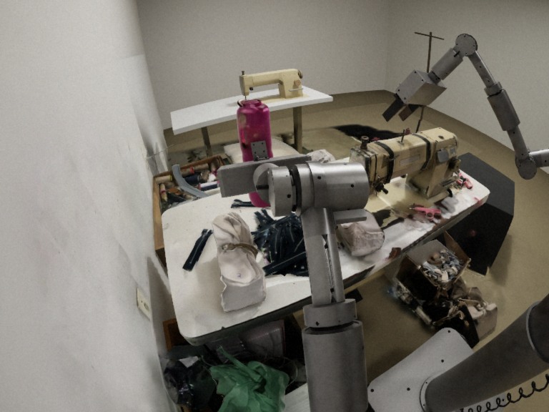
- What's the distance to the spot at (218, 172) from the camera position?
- around 378 mm
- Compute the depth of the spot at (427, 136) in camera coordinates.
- around 680 mm
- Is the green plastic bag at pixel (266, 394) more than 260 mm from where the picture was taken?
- yep
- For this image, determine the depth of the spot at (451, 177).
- around 776 mm
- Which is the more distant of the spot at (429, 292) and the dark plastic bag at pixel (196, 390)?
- the spot at (429, 292)
